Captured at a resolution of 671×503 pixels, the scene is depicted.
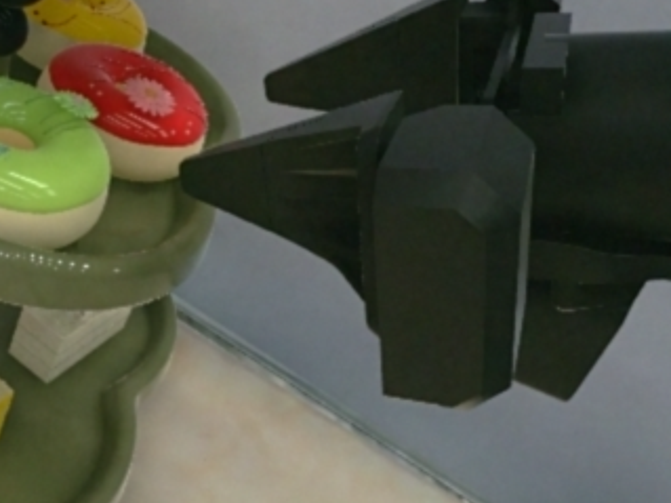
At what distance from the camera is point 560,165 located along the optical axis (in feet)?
0.706

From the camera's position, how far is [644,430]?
1.626 feet

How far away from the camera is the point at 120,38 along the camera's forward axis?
1.053 feet

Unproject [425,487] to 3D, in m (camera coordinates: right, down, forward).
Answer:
(0.046, 0.129, 0.446)

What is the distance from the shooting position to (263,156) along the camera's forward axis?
212 millimetres

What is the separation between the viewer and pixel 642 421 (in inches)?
19.44

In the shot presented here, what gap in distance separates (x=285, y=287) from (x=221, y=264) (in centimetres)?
4.6

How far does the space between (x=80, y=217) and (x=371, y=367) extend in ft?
1.059

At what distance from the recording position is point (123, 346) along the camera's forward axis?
408 mm

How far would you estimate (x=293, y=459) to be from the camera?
1.354 ft

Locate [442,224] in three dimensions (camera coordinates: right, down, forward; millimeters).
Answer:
(20, -5, 158)

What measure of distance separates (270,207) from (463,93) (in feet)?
0.341

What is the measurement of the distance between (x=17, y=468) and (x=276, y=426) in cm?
14.8

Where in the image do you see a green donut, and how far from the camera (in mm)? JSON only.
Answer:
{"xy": [45, 173], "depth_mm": 217}

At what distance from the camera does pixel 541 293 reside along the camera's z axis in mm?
242
